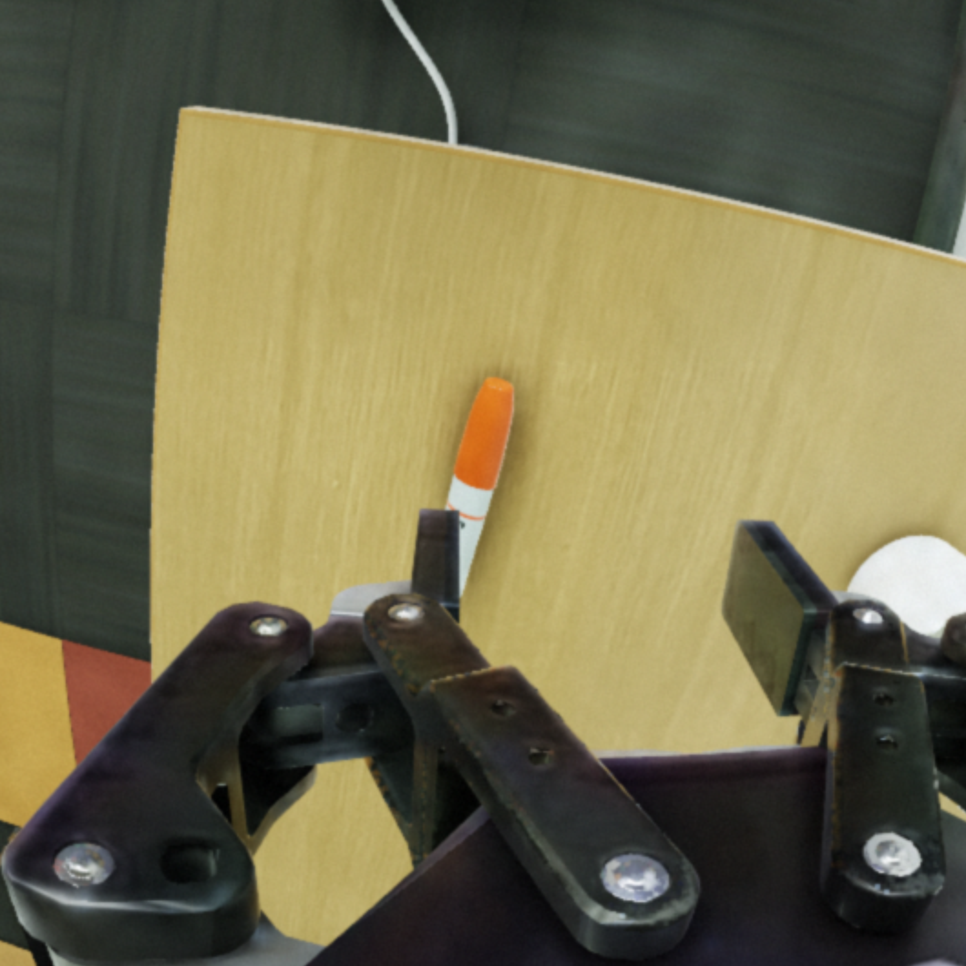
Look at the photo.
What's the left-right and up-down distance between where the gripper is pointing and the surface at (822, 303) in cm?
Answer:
Aiming the tool tip at the surface at (822, 303) without moving forward requires 14.8 centimetres right and 1.1 centimetres up.
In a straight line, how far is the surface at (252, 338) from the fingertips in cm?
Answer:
The distance from the fingertips to the surface at (252, 338) is 27.2 centimetres.
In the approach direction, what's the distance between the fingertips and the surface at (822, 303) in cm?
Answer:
Counting only the direction the gripper points, the surface at (822, 303) is ahead of the jaw tips by 23.0 centimetres.
